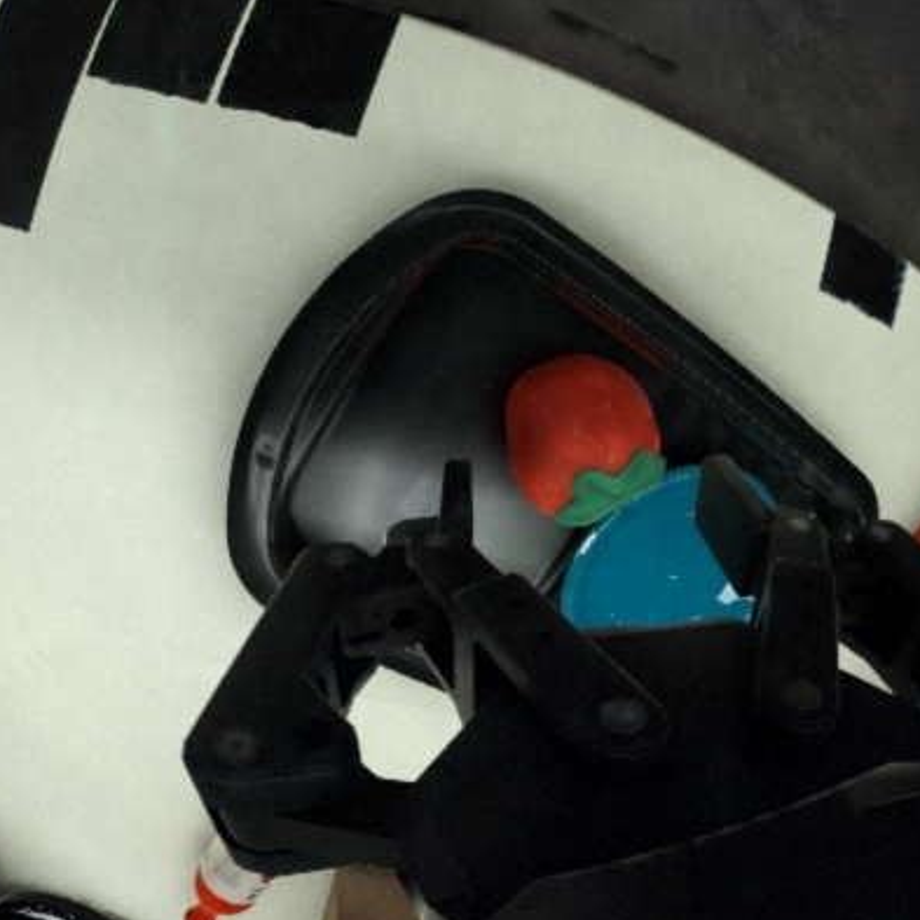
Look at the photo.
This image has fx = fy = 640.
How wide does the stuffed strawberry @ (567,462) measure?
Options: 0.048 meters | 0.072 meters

0.048 meters

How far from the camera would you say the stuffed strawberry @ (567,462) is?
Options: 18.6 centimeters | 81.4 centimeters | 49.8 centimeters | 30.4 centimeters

18.6 centimeters

